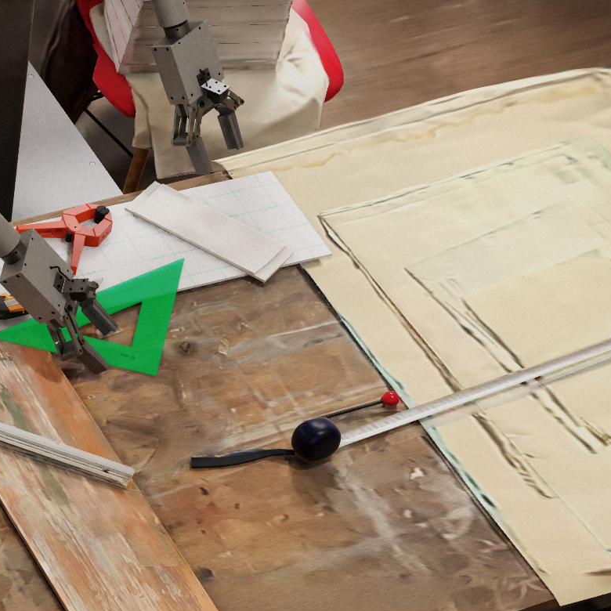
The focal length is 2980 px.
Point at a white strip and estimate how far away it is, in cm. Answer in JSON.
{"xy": [241, 245], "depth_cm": 440.7}
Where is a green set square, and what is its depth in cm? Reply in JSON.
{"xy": [161, 281], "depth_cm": 433.4}
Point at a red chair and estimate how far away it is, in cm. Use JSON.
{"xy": [111, 81], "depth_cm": 509.0}
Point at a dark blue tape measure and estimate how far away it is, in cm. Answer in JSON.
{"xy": [311, 448], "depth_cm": 409.5}
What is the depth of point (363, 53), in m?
5.96
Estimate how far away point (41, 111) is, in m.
5.02
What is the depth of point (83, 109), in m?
5.38
